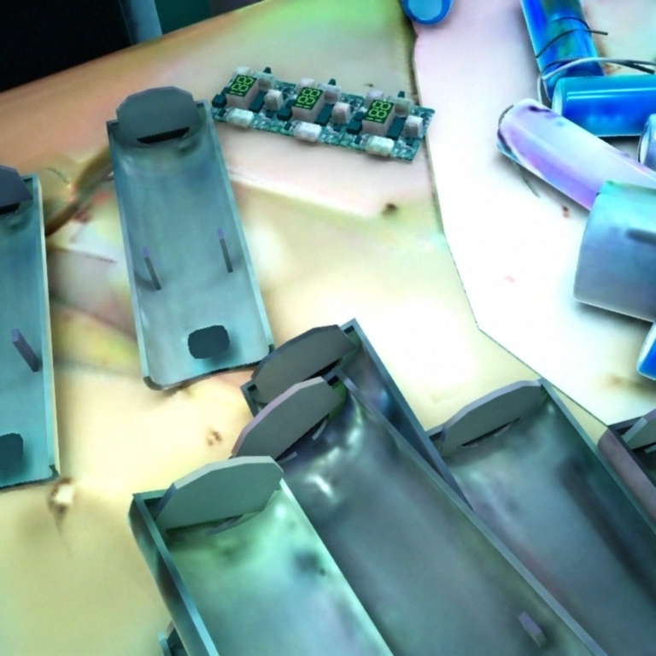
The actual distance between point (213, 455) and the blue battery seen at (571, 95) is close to 149 millimetres.
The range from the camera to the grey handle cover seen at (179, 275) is 223 millimetres.
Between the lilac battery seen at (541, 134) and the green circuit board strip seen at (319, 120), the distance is 74 millimetres.
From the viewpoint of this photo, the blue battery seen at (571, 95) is 232 millimetres away.
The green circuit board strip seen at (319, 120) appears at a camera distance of 257 millimetres.
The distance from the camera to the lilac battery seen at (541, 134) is 224 millimetres.
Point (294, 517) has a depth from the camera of 149 millimetres.
